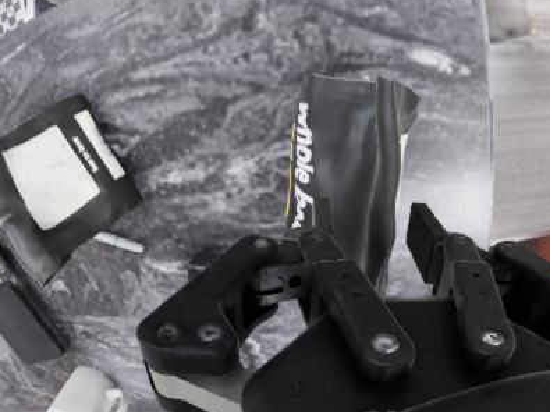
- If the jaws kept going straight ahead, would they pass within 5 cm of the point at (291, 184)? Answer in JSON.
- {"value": true}
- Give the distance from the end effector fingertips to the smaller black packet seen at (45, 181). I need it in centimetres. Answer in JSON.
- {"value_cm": 25.8}
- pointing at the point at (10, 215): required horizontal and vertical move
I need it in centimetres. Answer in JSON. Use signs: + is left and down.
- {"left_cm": 25.6, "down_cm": 2.4}
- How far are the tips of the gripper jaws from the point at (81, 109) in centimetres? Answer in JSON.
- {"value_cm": 28.6}
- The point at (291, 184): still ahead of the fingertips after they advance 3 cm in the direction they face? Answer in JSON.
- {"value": true}
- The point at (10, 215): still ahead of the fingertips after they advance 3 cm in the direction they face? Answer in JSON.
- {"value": true}
